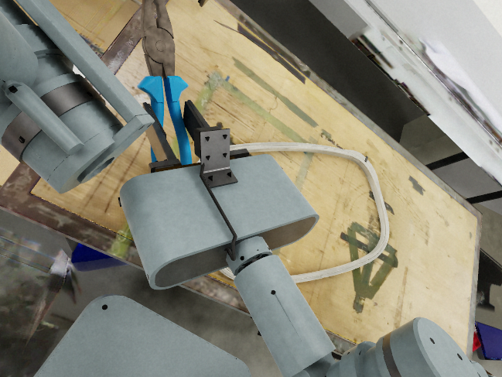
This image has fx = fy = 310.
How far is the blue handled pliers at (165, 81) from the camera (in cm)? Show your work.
Physical size: about 4.5 cm
Endpoints: (139, 89), (180, 77)
Size in pixels = sqrt((180 - 139)^2 + (89 - 77)^2) = 43 px
Depth = focal length * physical size / size in pixels = 310 * 4.5 / 43 = 32.4 cm
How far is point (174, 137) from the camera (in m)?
0.414
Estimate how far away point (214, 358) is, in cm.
83.2
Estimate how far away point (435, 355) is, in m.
0.151
